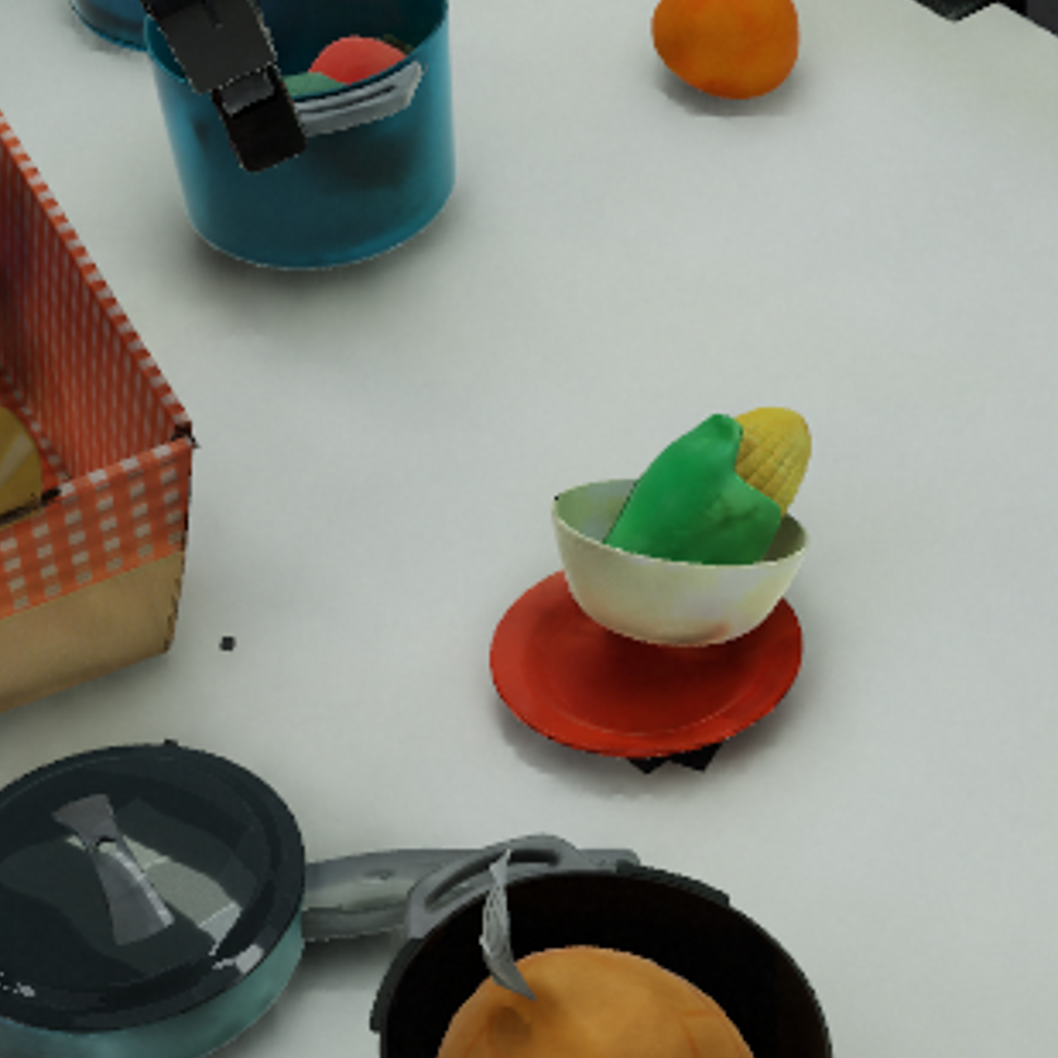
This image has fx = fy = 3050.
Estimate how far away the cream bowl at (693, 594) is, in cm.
94.2
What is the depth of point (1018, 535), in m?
1.01
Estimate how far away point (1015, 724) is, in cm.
94.6
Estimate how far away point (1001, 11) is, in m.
1.23
